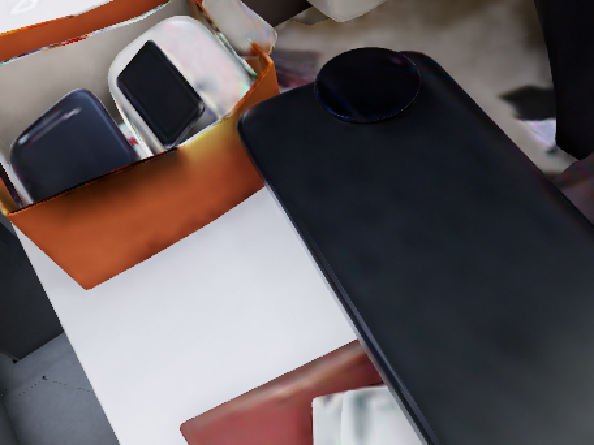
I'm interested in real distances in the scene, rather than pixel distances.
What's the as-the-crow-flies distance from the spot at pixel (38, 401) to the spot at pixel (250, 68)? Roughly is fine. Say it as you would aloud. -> twenty-five inches
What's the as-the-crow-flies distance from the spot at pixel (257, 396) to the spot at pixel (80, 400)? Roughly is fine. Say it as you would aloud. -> twenty-three inches
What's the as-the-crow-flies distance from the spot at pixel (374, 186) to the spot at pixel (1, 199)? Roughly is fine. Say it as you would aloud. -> four inches
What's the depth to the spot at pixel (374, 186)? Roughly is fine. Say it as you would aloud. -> six inches
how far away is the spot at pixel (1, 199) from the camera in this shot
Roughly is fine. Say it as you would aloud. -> five inches
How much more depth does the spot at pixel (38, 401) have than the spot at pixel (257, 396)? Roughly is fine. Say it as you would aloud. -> nineteen inches
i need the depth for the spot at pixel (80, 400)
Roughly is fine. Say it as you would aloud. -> twenty-five inches
